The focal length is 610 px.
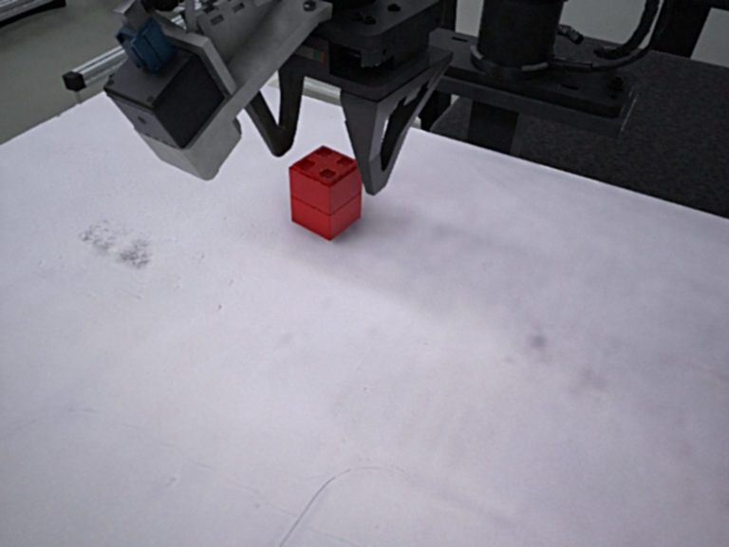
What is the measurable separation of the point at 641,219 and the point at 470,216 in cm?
10.9

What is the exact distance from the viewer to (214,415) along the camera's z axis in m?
0.271

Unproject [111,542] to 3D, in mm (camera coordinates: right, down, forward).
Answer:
(-96, 102, 229)

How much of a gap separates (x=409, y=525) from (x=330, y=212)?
17.6cm

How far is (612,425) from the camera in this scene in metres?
0.274

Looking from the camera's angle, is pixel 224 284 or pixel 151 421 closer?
pixel 151 421

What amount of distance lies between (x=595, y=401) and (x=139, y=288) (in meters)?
0.239

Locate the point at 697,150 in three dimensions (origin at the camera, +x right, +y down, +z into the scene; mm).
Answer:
(401, -148, 731)

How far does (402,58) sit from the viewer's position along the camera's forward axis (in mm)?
270

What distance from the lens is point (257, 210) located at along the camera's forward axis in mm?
381

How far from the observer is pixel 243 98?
247 mm

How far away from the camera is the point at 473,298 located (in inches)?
13.00

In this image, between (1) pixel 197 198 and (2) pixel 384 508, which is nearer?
(2) pixel 384 508

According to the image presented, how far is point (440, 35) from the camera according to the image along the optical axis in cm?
55.3

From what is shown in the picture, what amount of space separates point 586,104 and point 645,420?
28.2 cm

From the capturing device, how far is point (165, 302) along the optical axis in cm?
32.1

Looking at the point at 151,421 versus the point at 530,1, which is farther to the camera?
the point at 530,1
